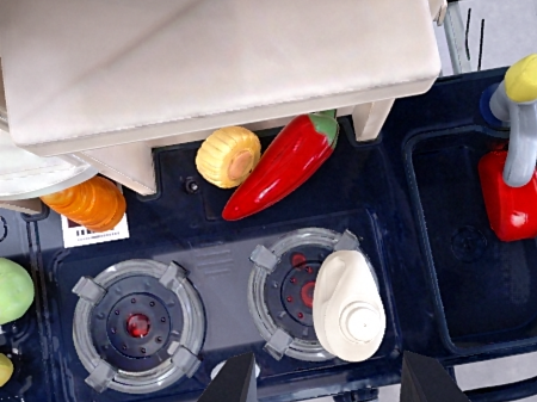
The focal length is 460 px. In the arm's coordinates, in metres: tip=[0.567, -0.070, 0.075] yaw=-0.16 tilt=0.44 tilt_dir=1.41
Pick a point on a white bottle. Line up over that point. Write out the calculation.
White bottle: pixel (355, 300)
Where the gripper would land: (318, 339)
Error right in the image ≈ 0.013 m
Error up in the image ≈ 0.027 m
Image right, in the arm's axes = (cos(yaw), sin(yaw)) = (cos(-0.16), sin(-0.16)) = (0.987, -0.159)
Image up, in the arm's axes = (-sin(yaw), cos(yaw)) = (0.159, 0.987)
Move = error right × image right + error up × image up = 0.013 × (0.987, -0.159) + 0.027 × (0.159, 0.987) = (0.017, 0.025) m
Target = tip + move = (0.567, -0.070) + (0.017, 0.025) = (0.584, -0.045) m
Distance to move = √(0.017² + 0.025²) = 0.030 m
Lined up before the move (within 0.02 m)? 0.030 ≥ 0.02, so no
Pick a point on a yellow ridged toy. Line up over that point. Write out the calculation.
Yellow ridged toy: pixel (226, 169)
Where the gripper would land: (318, 339)
Error right in the image ≈ -0.055 m
Error up in the image ≈ 0.100 m
Image right, in the arm's axes = (cos(yaw), sin(yaw)) = (cos(-0.16), sin(-0.16)) = (0.987, -0.159)
Image up, in the arm's axes = (-sin(yaw), cos(yaw)) = (0.159, 0.987)
Move = error right × image right + error up × image up = -0.055 × (0.987, -0.159) + 0.100 × (0.159, 0.987) = (-0.038, 0.107) m
Target = tip + move = (0.567, -0.070) + (-0.038, 0.107) = (0.529, 0.037) m
Distance to move = √((-0.038)² + 0.107²) = 0.114 m
Lined up before the move (within 0.02 m)? 0.114 ≥ 0.02, so no
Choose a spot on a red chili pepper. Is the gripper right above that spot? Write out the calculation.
Red chili pepper: pixel (321, 127)
Where the gripper would land: (318, 339)
Error right in the image ≈ 0.001 m
Error up in the image ≈ 0.125 m
Image right, in the arm's axes = (cos(yaw), sin(yaw)) = (cos(-0.16), sin(-0.16)) = (0.987, -0.159)
Image up, in the arm's axes = (-sin(yaw), cos(yaw)) = (0.159, 0.987)
Move = error right × image right + error up × image up = 0.001 × (0.987, -0.159) + 0.125 × (0.159, 0.987) = (0.021, 0.123) m
Target = tip + move = (0.567, -0.070) + (0.021, 0.123) = (0.588, 0.053) m
Distance to move = √(0.021² + 0.123²) = 0.125 m
Lined up (within 0.02 m)? 0.125 ≥ 0.02, so no
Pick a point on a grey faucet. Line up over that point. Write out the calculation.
Grey faucet: pixel (522, 96)
Where the gripper would land: (318, 339)
Error right in the image ≈ 0.111 m
Error up in the image ≈ 0.137 m
Image right, in the arm's axes = (cos(yaw), sin(yaw)) = (cos(-0.16), sin(-0.16)) = (0.987, -0.159)
Image up, in the arm's axes = (-sin(yaw), cos(yaw)) = (0.159, 0.987)
Move = error right × image right + error up × image up = 0.111 × (0.987, -0.159) + 0.137 × (0.159, 0.987) = (0.131, 0.118) m
Target = tip + move = (0.567, -0.070) + (0.131, 0.118) = (0.698, 0.048) m
Distance to move = √(0.131² + 0.118²) = 0.176 m
Lined up before the move (within 0.02 m)? 0.176 ≥ 0.02, so no
